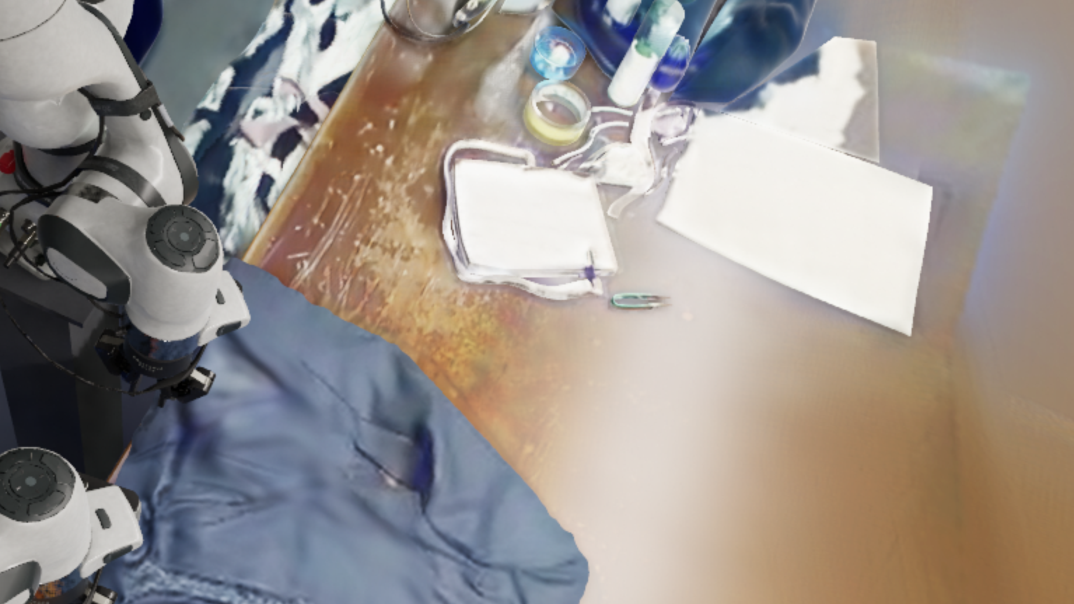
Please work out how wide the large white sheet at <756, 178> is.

Edge to edge, the large white sheet at <756, 178> spans about 0.4 metres.

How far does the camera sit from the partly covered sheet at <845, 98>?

The partly covered sheet at <845, 98> lies at roughly 1.9 metres from the camera.

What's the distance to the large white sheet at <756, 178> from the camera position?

From the viewpoint of this photo, the large white sheet at <756, 178> is 1.8 metres away.

